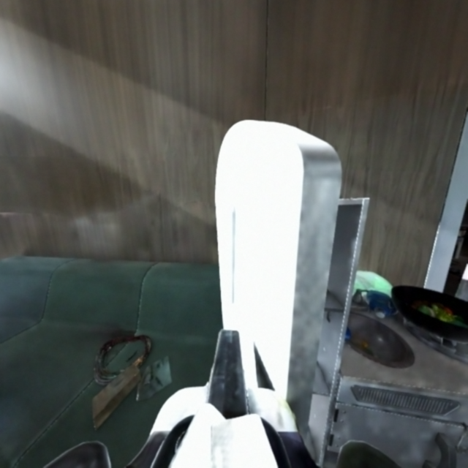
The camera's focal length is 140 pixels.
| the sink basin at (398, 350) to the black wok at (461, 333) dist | 12.8 centimetres |
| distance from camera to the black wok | 30.6 centimetres |
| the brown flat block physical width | 9.0 centimetres |
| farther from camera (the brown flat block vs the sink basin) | The brown flat block |
